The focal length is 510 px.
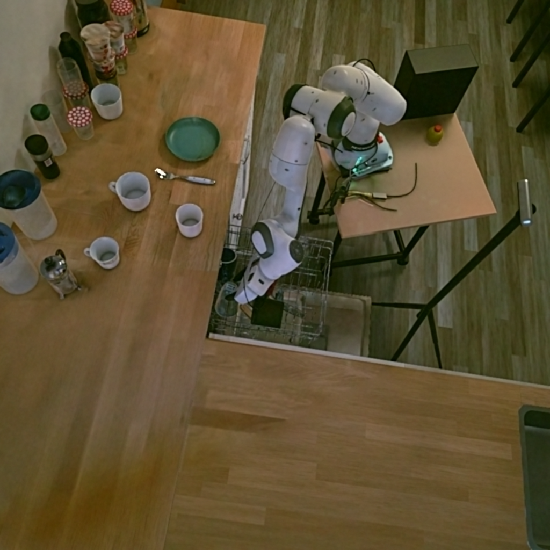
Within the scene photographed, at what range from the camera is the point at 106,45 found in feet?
5.42

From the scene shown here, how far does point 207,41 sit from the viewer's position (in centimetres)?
198.6

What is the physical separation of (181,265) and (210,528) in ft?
2.45

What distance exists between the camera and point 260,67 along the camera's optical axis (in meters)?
3.18

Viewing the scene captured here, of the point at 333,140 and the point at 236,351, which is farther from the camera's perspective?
the point at 333,140

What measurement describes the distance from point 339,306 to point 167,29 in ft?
4.38

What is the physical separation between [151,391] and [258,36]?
143.5 centimetres

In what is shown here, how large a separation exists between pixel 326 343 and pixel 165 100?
116.0cm

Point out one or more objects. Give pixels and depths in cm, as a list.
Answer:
- jar (42,160): 156.9 cm
- green plate (204,136): 179.1 cm
- wide white vessel (130,183): 165.4 cm
- clear pitcher (35,220): 147.9 cm
- white cup (106,106): 172.1 cm

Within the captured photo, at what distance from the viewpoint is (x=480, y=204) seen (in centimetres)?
191.6

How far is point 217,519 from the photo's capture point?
1.30 m

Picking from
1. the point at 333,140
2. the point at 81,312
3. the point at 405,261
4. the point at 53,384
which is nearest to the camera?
the point at 53,384

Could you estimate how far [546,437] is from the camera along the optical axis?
1.64m

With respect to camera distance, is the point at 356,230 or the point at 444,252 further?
the point at 444,252

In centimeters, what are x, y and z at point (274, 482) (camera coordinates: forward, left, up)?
(135.3, 0.2, -55.2)

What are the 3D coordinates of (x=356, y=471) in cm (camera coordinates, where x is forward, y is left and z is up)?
(138.1, -22.2, -53.5)

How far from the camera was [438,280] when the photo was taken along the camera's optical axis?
266.8 centimetres

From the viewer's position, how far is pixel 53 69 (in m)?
1.71
